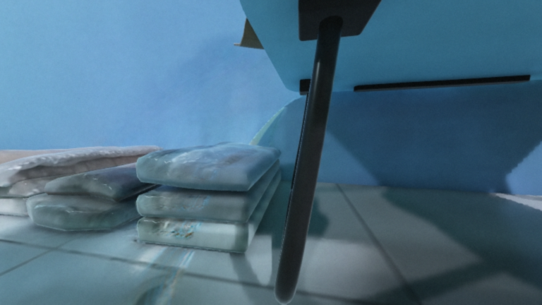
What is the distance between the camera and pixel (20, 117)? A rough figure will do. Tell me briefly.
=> Close to 72 cm.
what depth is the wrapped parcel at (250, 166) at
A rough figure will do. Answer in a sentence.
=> The wrapped parcel at (250, 166) sits about 22 cm away.
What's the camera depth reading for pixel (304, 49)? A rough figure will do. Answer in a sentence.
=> It's roughly 20 cm from the lens.
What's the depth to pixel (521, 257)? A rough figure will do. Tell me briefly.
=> 19 cm.
